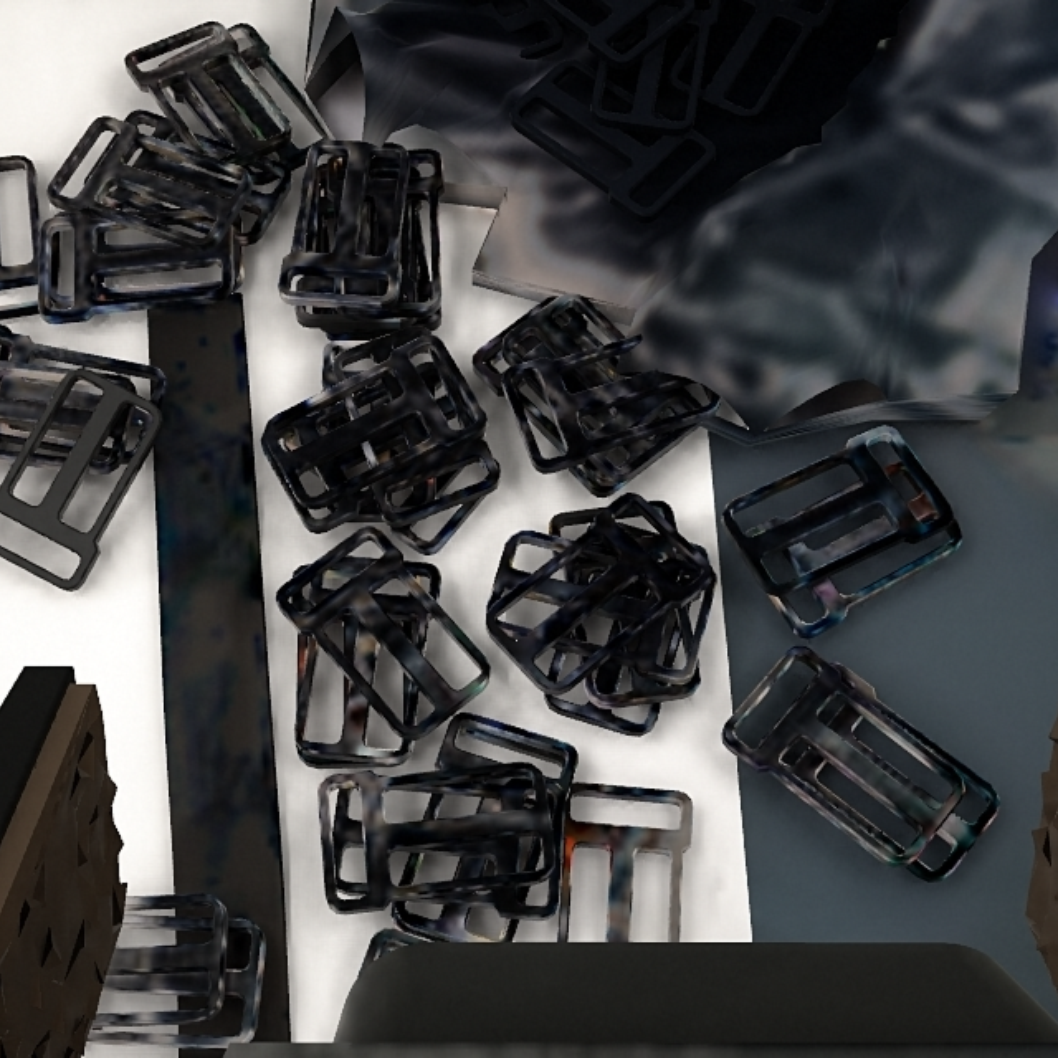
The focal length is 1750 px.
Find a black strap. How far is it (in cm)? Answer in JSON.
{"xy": [189, 347], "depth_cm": 31.4}
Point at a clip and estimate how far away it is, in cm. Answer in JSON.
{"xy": [534, 14], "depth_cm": 32.9}
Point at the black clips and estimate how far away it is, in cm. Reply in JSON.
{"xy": [428, 189], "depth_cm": 32.1}
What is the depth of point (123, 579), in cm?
29.6
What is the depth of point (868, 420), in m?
0.310
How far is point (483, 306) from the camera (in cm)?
32.2
